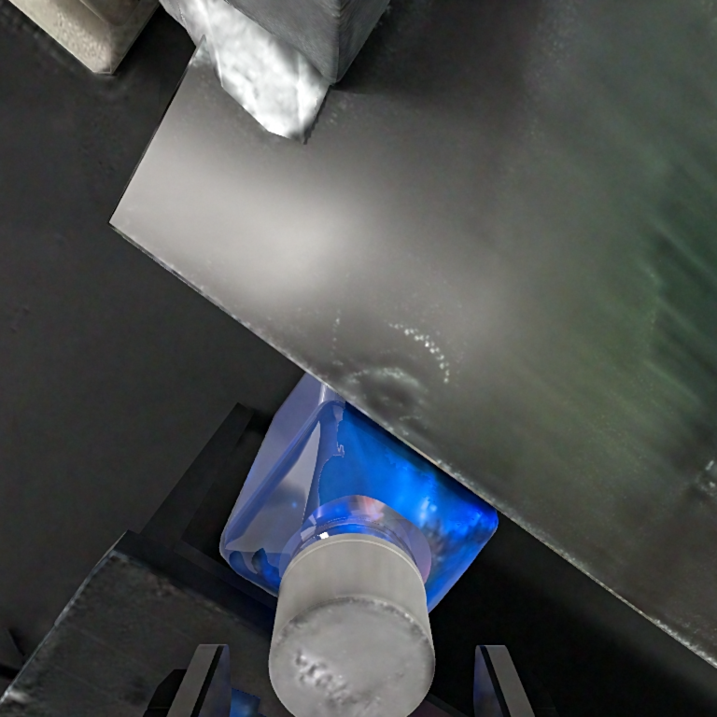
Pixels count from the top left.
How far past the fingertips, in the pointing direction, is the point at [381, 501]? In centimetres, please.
about 2.9 centimeters
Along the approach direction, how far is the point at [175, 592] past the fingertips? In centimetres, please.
about 2.4 centimeters
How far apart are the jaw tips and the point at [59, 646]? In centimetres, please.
about 9.5 centimeters
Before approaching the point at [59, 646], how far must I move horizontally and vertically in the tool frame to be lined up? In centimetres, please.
left 9.1 centimeters and down 1.1 centimeters
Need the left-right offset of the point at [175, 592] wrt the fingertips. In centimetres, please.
left 5.4 centimeters
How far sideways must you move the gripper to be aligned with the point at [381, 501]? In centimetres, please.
right 0.9 centimeters
